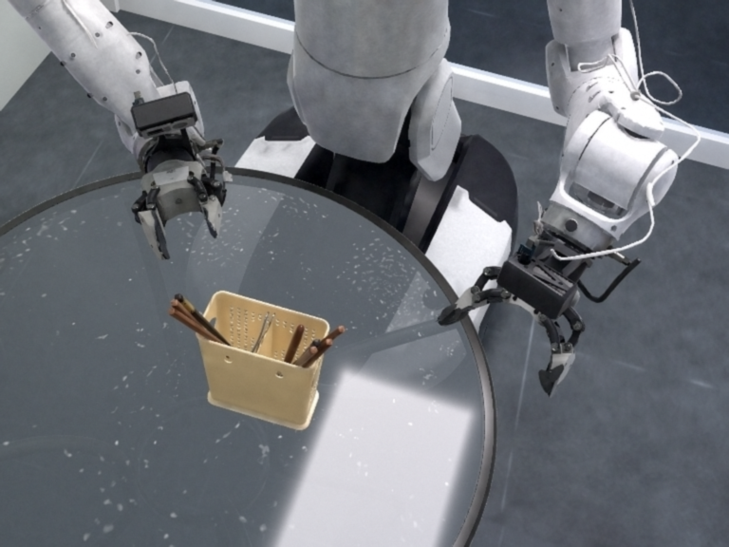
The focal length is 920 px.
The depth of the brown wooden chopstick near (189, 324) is 1.00 m.
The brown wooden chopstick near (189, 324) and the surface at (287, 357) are 0.15 m apart.
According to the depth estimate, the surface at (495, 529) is 1.87 m from the camera.
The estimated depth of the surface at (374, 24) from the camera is 1.21 m.
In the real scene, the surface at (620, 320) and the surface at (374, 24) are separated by 1.25 m, point to point.
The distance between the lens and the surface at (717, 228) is 2.42 m.
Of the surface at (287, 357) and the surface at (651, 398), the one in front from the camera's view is the surface at (287, 357).
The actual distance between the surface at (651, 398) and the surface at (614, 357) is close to 0.13 m.
